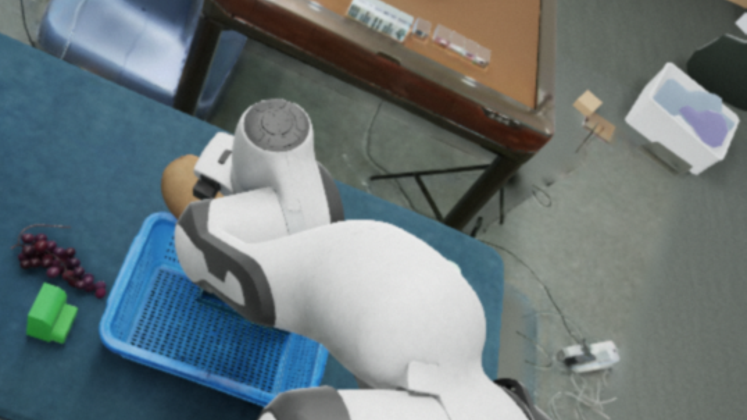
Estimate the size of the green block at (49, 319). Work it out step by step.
Physical span ≈ 8.4 cm
Edge pixels: (41, 339), (63, 290)
Apparent span = √((63 − 41)² + (339 − 290)²) = 54 px
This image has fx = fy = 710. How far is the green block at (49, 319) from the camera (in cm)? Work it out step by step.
Distance = focal length × physical span / apparent span = 710 × 8.4 / 54 = 110.4 cm
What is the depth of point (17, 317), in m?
1.118
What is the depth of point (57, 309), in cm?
108.9
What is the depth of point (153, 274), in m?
1.237
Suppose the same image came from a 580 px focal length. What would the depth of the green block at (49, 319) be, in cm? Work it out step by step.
Distance = focal length × physical span / apparent span = 580 × 8.4 / 54 = 90.2 cm
